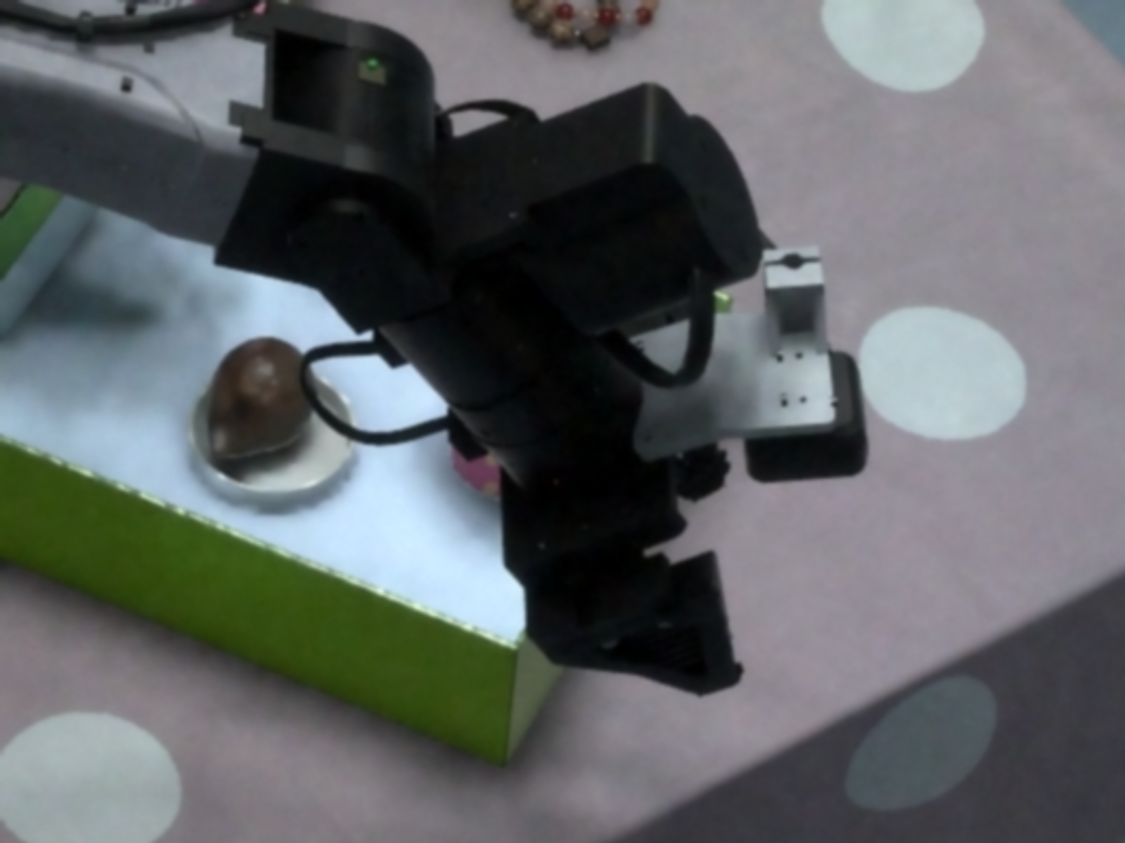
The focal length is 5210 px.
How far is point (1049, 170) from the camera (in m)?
2.242
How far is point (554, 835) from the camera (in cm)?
200.4
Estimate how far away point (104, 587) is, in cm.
203.8
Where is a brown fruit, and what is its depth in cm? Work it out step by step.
Pixel: (265, 369)
Opposite edges: (244, 341), (265, 451)
Size in pixels = √((265 − 244)² + (451 − 341)²) = 112 px
Actual size ≈ 4.4 cm
Depth = focal length × actual size / size in pixels = 5210 × 4.4 / 112 = 204.7 cm
